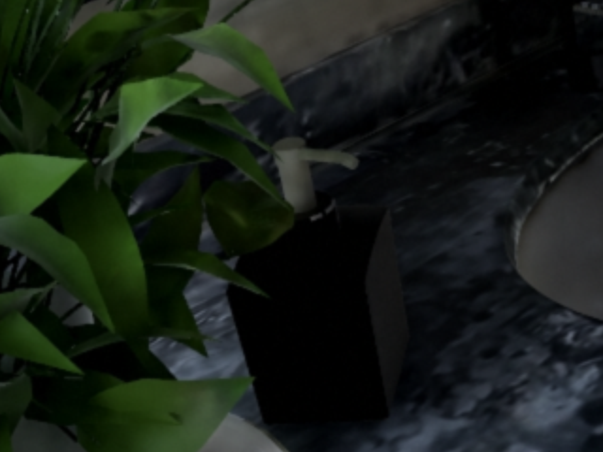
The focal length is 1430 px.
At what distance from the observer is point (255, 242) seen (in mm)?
599

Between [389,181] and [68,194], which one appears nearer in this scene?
[68,194]

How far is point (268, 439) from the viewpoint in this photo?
0.675 metres

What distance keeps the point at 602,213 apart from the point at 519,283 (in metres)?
0.222

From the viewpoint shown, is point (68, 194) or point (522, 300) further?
point (522, 300)

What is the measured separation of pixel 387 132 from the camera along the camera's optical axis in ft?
3.424

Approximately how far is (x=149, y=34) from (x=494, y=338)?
0.277 meters

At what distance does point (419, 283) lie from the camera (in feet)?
2.768

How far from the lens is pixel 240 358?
808 mm

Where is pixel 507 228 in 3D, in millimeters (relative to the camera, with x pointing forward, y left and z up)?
(892, -129, -2)

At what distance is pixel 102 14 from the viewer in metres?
0.543

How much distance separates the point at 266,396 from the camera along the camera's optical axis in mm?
734

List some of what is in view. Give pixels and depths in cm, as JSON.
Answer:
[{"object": "black soap dispenser", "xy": [340, 294], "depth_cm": 69.3}]

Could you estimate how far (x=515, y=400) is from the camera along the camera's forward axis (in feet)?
2.364

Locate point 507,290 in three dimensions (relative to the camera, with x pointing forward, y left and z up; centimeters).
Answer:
(81.6, -11.8, -3.7)

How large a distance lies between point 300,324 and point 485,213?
0.238m

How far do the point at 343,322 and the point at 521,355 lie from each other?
11.2cm

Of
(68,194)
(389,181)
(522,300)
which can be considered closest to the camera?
(68,194)
